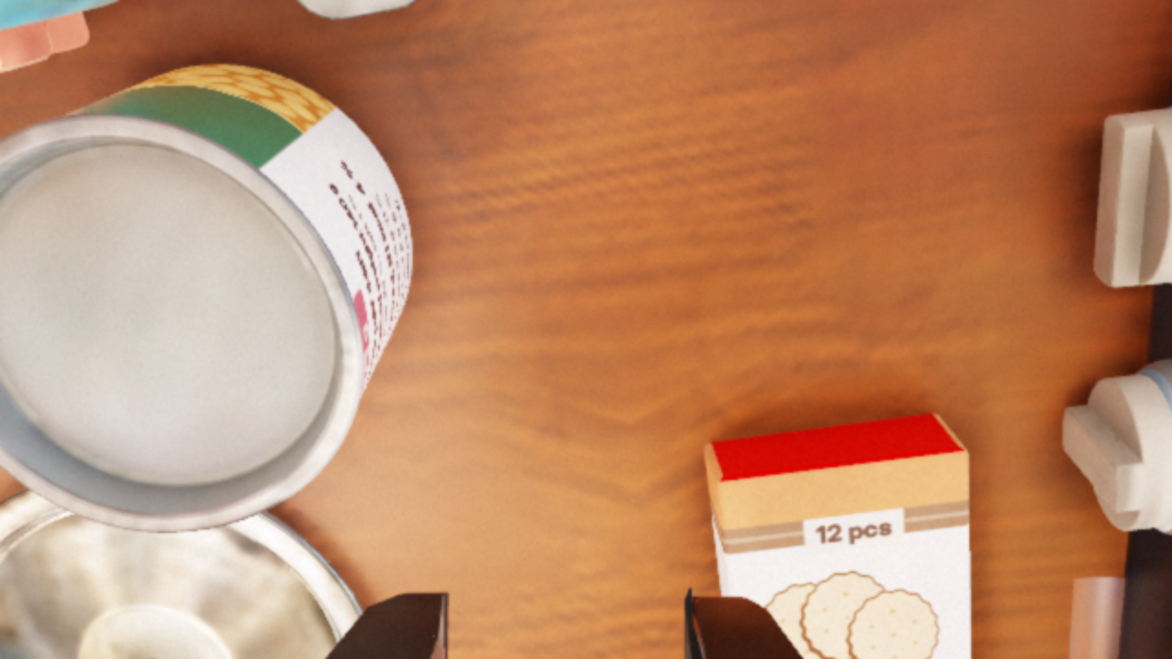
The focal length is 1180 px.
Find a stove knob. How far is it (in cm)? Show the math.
Location: (1145, 185)
Opposite edges: (1149, 284), (1162, 109)
Size in the image = sqrt((1162 - 1149)^2 + (284 - 109)^2) = 175 px
True size: about 2.9 cm
Distance = focal length * true size / size in the image = 1180 * 2.9 / 175 = 19.6 cm
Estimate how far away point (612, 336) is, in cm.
23.3
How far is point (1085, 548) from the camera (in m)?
0.253
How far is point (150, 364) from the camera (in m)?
0.184
